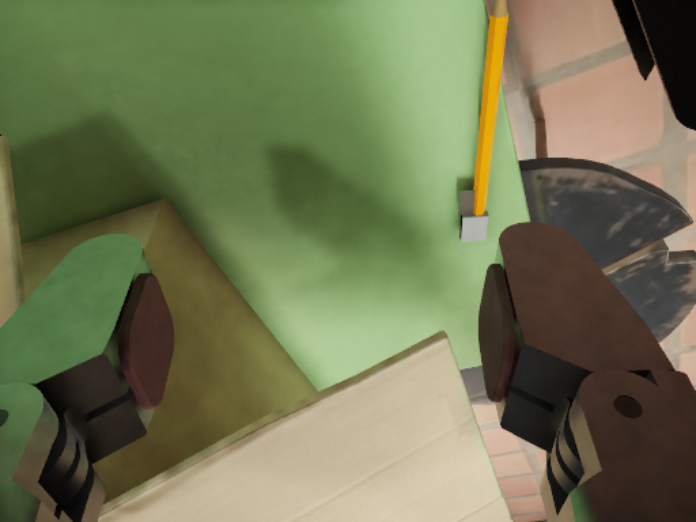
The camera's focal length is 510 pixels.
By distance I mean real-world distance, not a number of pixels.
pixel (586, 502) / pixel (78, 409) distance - 0.105 m
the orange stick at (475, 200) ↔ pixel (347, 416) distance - 0.145 m
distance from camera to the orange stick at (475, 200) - 0.280 m
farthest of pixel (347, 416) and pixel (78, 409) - pixel (347, 416)
